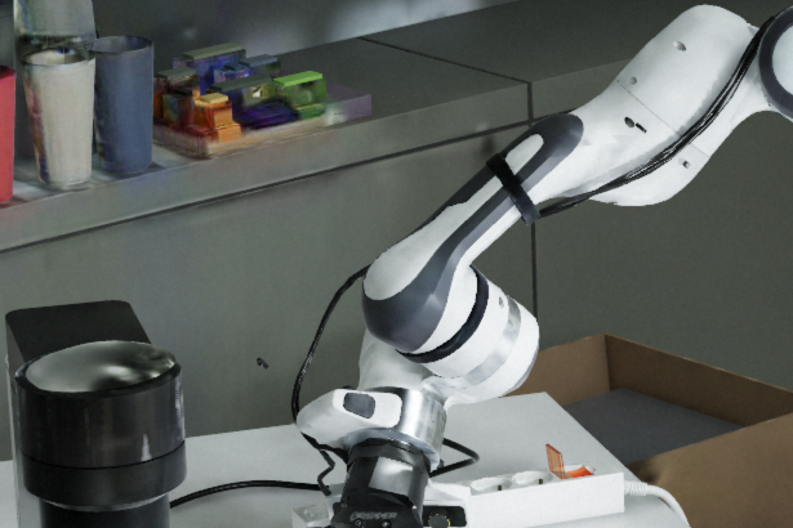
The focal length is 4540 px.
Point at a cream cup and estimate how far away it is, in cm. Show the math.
Position in the image: (58, 112)
Endpoints: (57, 47), (57, 185)
Span in pixels = 185 - 47 = 138 px
Actual span ≈ 16.2 cm
Depth = focal length × actual span / span in pixels = 4540 × 16.2 / 138 = 533.0 cm
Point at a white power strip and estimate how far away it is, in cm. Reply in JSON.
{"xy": [577, 501], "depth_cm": 429.8}
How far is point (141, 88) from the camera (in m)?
5.266
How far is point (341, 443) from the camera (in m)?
4.113
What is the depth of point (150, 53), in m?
5.264
